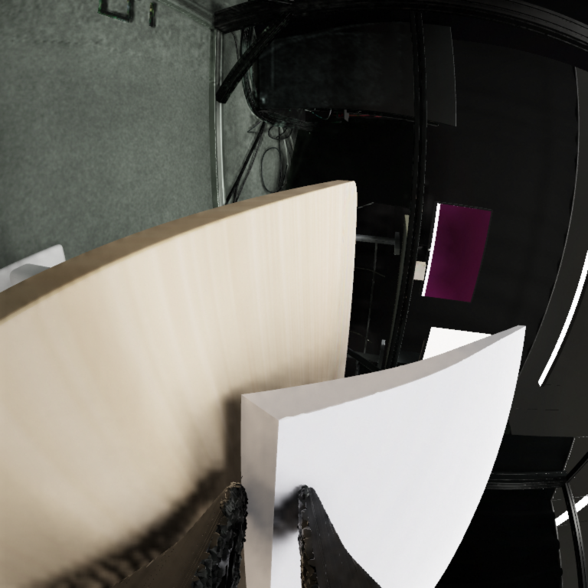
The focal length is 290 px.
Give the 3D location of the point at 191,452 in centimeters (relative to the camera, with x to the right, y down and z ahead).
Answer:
(-2.9, 4.5, 6.9)

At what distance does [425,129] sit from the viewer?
0.714 m

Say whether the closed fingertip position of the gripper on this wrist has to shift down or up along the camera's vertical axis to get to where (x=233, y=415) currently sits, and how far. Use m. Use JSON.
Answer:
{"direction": "up", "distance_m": 0.025}

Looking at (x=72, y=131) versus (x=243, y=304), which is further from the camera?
(x=72, y=131)

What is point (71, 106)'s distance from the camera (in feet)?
1.347

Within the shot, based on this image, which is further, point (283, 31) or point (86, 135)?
point (283, 31)

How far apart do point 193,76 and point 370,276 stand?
164.0 centimetres

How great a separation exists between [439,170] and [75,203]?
182.0 centimetres

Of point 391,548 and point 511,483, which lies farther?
point 511,483

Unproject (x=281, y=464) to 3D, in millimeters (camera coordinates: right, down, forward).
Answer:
(-3, 45, 67)

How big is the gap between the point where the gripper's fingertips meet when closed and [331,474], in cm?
2.1

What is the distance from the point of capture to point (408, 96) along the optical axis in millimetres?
869

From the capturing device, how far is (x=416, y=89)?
2.202 ft

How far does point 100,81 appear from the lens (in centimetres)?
45.4

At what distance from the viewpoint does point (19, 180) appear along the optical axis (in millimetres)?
354

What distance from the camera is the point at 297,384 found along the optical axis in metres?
0.164

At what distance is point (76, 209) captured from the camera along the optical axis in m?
0.508

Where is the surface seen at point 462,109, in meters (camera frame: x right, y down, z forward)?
(1.019, -1.116, 1.280)

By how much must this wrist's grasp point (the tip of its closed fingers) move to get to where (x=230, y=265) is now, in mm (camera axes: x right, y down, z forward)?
(-11, -74, 1)

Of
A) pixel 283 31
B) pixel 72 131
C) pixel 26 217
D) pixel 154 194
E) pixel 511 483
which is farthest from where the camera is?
pixel 511 483

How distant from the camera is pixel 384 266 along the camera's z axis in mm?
1912

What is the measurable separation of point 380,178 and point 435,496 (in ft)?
4.708

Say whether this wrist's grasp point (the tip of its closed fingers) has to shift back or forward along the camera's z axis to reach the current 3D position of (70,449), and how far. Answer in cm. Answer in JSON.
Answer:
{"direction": "back", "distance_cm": 4.5}

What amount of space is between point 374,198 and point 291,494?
142.4 centimetres

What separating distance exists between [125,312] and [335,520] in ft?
0.336

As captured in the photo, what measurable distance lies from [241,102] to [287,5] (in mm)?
501

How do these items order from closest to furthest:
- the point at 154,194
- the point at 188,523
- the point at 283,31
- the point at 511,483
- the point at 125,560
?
1. the point at 125,560
2. the point at 188,523
3. the point at 154,194
4. the point at 283,31
5. the point at 511,483
